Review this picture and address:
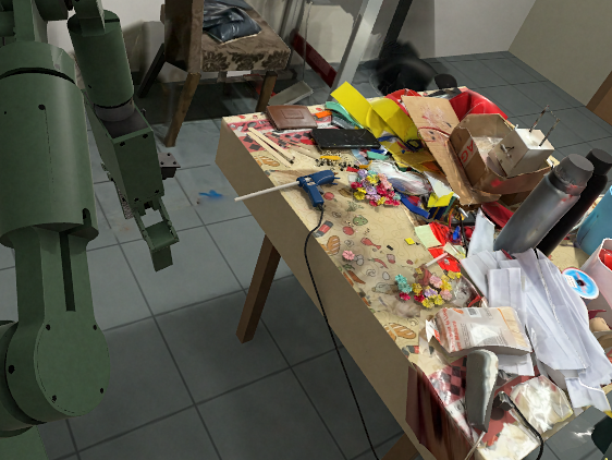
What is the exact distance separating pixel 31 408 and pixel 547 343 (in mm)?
825

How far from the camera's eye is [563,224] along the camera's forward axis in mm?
1062

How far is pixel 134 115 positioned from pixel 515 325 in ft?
2.36

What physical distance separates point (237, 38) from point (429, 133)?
4.254ft

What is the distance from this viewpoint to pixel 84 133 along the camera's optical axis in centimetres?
37.7

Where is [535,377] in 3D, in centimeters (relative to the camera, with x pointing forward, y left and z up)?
(88.9, -38.1, -24.5)

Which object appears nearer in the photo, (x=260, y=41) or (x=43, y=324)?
(x=43, y=324)

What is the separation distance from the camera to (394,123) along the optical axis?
126.9 cm

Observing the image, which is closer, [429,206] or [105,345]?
[105,345]

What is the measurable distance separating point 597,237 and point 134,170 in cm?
101.7

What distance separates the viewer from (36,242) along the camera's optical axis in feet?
1.10

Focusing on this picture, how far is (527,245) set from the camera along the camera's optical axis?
3.458 feet

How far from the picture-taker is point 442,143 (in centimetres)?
122.0

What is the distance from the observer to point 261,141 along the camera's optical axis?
1.18 meters

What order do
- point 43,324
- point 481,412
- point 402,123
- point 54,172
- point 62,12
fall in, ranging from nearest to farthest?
point 43,324 → point 54,172 → point 62,12 → point 481,412 → point 402,123

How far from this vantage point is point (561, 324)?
3.050 ft

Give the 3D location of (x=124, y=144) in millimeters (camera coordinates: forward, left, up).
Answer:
(497, 172, 81)
